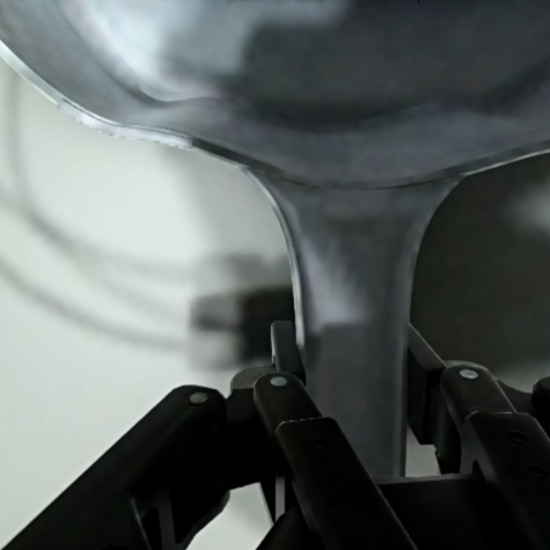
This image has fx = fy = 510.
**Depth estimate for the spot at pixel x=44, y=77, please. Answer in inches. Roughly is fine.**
5 inches.

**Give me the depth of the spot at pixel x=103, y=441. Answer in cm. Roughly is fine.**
21 centimetres.

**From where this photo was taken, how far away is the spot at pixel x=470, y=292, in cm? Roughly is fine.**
21 centimetres.

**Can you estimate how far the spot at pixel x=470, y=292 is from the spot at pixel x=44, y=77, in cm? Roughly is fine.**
17 centimetres.

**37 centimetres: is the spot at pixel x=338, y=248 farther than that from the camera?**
No.

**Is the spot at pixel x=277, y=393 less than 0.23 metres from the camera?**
Yes.

